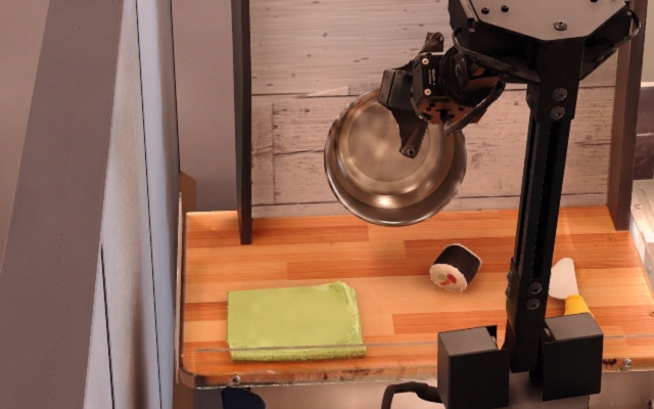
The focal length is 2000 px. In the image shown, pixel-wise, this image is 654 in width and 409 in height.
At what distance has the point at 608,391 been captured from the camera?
64.45 inches

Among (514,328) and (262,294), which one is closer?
(514,328)

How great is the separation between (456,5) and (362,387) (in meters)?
0.50

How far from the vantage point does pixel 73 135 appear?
1.45 m

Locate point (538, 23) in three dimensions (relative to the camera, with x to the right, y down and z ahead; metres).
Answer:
(0.124, -0.107, 1.179)

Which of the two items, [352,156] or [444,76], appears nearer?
[444,76]

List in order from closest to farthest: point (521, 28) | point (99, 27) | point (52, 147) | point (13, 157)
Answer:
1. point (521, 28)
2. point (52, 147)
3. point (99, 27)
4. point (13, 157)

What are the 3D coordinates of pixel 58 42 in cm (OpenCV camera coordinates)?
(-21.3, -12.9, 159.3)

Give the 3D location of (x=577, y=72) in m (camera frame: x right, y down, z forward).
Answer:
(0.148, -0.078, 1.186)

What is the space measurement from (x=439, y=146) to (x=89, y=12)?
311 mm

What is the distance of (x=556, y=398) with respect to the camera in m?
1.36

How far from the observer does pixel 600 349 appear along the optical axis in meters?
1.35

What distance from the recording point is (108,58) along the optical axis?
1565mm

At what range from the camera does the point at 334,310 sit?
5.413ft

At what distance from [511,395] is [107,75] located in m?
0.41

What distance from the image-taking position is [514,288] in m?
1.31

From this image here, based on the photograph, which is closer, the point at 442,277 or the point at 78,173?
the point at 78,173

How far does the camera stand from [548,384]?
135.2 centimetres

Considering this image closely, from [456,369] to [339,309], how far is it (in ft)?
1.09

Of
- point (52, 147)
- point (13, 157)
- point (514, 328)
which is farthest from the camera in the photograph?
point (13, 157)

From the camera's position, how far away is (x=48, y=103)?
1.50 meters

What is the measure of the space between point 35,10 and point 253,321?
1975mm

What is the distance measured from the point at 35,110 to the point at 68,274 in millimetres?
240
